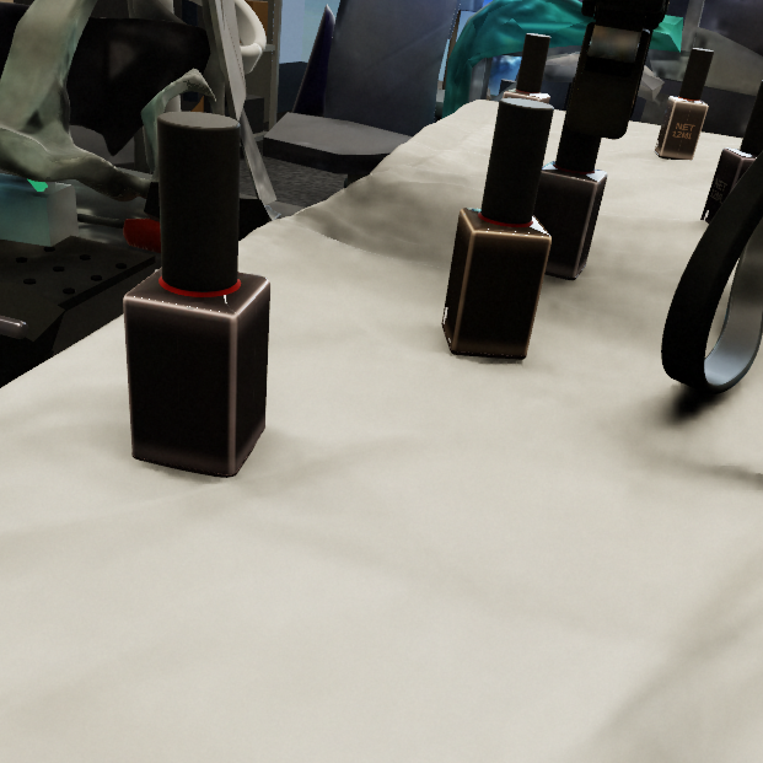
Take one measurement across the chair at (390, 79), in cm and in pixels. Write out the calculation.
Real size ≈ 37.0 cm
Opposite edges: (330, 49), (435, 102)
Size in pixels = √((435 - 330)² + (102 - 49)²) = 118 px
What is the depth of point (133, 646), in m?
0.142
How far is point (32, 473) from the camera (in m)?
0.182
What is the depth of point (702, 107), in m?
0.614
